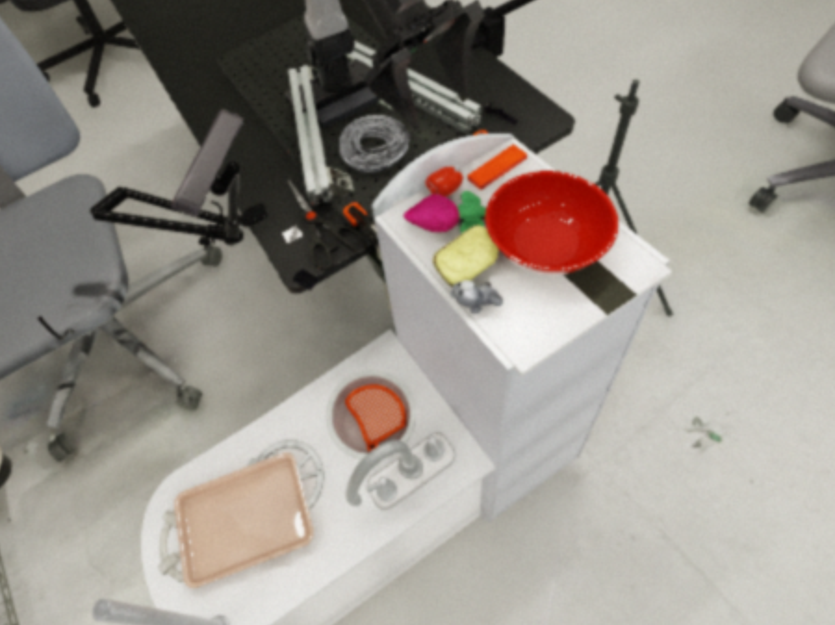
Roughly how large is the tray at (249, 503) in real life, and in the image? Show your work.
True size ≈ 21.6 cm
Opposite edges: (180, 543), (305, 495)
Size in pixels = √((305 − 180)² + (543 − 495)²) = 134 px
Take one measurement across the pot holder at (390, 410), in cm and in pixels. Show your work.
True size ≈ 10.0 cm
Opposite edges: (365, 385), (389, 436)
Size in pixels = √((389 − 365)² + (436 − 385)²) = 56 px
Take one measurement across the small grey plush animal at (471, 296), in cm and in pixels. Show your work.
True size ≈ 6.5 cm
Opposite edges: (449, 294), (502, 299)
Size in pixels = √((502 − 449)² + (299 − 294)²) = 53 px
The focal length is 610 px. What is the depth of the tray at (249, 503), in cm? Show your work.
Depth = focal length × true size / size in pixels = 610 × 21.6 / 134 = 98.3 cm
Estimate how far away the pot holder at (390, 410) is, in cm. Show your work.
Depth = focal length × true size / size in pixels = 610 × 10.0 / 56 = 108.9 cm
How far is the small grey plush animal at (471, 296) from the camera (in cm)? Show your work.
Depth = focal length × true size / size in pixels = 610 × 6.5 / 53 = 74.8 cm
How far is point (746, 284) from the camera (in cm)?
159.3
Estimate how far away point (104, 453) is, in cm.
159.3
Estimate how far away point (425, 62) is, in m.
1.264
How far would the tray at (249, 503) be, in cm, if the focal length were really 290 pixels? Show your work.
Depth = focal length × true size / size in pixels = 290 × 21.6 / 134 = 46.7 cm
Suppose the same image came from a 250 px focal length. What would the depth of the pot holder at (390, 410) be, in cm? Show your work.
Depth = focal length × true size / size in pixels = 250 × 10.0 / 56 = 44.6 cm
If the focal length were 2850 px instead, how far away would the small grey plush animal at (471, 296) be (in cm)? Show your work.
Depth = focal length × true size / size in pixels = 2850 × 6.5 / 53 = 349.5 cm
